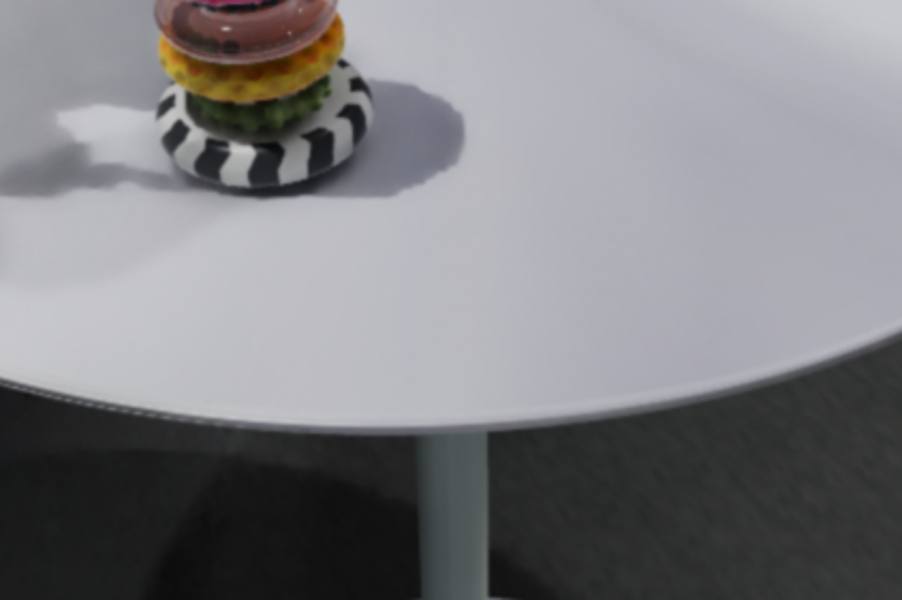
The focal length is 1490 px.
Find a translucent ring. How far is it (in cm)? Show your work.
Pixel: (197, 35)
Edges: (160, 32), (335, 12)
Size in the image = √((335 − 160)² + (32 − 12)²) = 176 px
Real size ≈ 7.9 cm
Depth = focal length × real size ÷ size in the image = 1490 × 7.9 ÷ 176 = 66.9 cm
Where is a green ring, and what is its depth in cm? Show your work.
Pixel: (253, 112)
Edges: (203, 117), (326, 97)
Size in the image = √((326 − 203)² + (117 − 97)²) = 125 px
Real size ≈ 5.9 cm
Depth = focal length × real size ÷ size in the image = 1490 × 5.9 ÷ 125 = 70.3 cm
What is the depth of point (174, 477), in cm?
195.3
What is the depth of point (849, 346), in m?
0.654
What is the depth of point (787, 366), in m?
0.641
